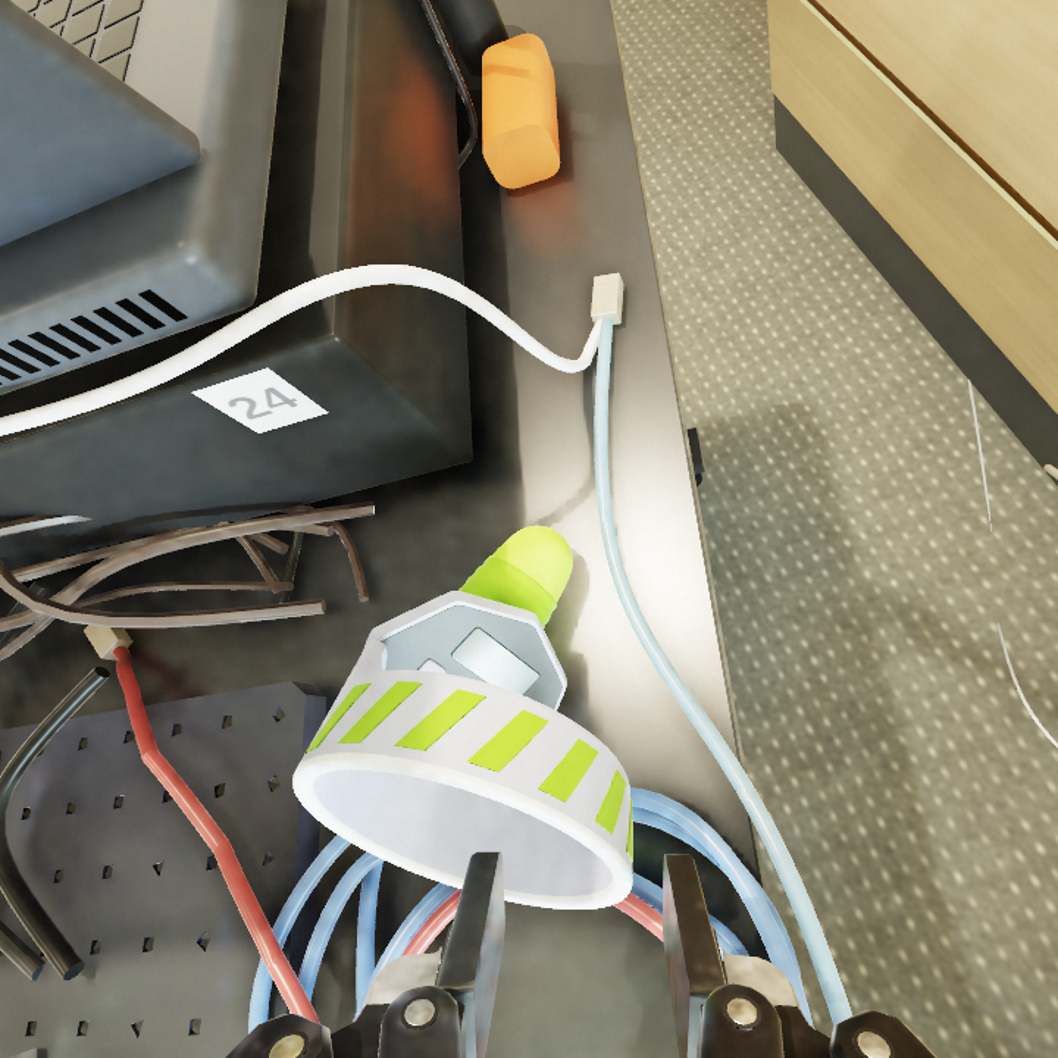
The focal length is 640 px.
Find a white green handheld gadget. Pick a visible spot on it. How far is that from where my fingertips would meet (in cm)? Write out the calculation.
Where the fingertips would meet: at (582, 885), depth ~ 14.8 cm
White green handheld gadget: at (479, 710), depth ~ 14.2 cm
Ahead = object depth - fingertip depth = 14.2 - 14.8 = -0.6 cm
Right of the fingertips ~ -2.3 cm
Down from the fingertips ~ -4.2 cm
Distance = sqrt(ahead**2 + right**2 + down**2) = sqrt((-0.6)**2 + (-2.3)**2 + (-4.2)**2) = 4.8 cm
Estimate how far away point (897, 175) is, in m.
0.881
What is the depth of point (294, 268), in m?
0.203
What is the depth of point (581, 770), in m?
0.143
